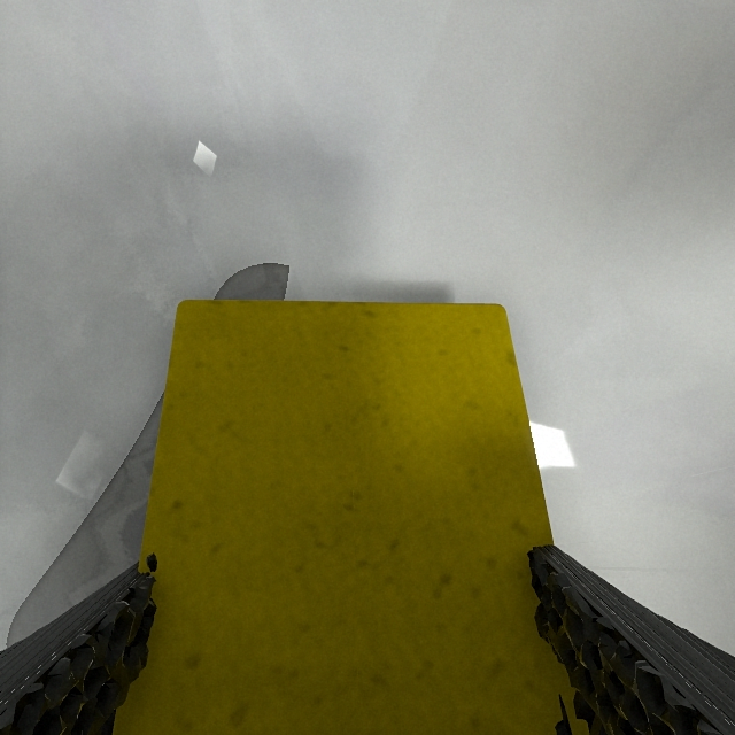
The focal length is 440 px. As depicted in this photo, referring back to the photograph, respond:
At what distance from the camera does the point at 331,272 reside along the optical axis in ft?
0.45

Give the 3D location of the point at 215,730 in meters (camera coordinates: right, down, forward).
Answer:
(-0.023, 0.054, 0.066)

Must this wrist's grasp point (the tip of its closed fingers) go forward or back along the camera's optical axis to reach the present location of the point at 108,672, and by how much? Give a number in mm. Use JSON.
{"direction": "back", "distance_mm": 37}

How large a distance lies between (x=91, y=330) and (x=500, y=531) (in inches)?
4.55

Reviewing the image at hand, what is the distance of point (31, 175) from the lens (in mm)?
105

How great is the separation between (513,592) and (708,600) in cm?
9.8

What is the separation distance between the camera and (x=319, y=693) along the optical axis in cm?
6.8

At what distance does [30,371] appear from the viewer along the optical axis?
0.11 meters

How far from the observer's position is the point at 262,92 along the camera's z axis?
122 mm

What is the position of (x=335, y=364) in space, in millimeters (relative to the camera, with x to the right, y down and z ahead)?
(-7, -1, 90)

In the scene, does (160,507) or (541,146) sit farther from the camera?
(541,146)

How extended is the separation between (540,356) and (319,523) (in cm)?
8.7

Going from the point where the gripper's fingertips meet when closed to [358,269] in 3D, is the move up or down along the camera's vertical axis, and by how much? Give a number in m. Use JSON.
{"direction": "up", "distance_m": 0.069}

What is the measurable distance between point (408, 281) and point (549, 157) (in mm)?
49

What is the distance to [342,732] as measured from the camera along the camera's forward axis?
0.218 feet

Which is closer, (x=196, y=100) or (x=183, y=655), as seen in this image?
(x=183, y=655)

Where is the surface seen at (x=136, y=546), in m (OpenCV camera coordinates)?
(-0.065, 0.050, 0.124)

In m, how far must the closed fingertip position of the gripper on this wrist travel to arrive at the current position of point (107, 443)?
0.08

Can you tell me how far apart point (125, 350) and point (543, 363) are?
4.84 inches

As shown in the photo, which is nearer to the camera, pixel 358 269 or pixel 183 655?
pixel 183 655

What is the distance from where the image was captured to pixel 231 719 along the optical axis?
66 mm

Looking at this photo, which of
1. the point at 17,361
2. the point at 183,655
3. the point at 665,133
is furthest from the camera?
the point at 17,361

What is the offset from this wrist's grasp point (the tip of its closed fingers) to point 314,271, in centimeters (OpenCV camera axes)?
(-1.4, -6.9, 4.4)

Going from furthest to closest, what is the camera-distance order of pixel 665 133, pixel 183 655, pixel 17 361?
pixel 17 361
pixel 665 133
pixel 183 655

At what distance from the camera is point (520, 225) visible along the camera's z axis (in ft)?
0.39

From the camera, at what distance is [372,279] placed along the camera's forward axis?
137 mm

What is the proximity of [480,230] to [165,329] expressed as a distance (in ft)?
0.31
